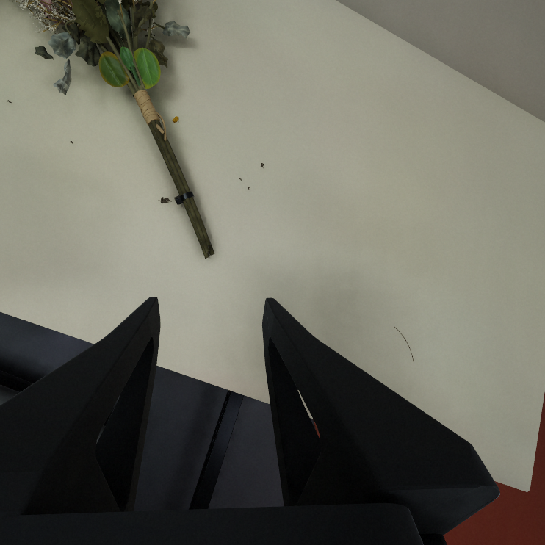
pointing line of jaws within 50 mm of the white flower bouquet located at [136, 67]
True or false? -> false
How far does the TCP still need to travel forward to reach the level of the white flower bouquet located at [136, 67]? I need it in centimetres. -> approx. 19.0 cm
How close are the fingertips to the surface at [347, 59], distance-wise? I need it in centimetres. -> approx. 32.1 cm
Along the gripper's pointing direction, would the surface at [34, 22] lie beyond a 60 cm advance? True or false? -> false
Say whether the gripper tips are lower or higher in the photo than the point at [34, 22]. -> lower
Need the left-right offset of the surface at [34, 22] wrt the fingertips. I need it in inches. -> left by 5.4 in
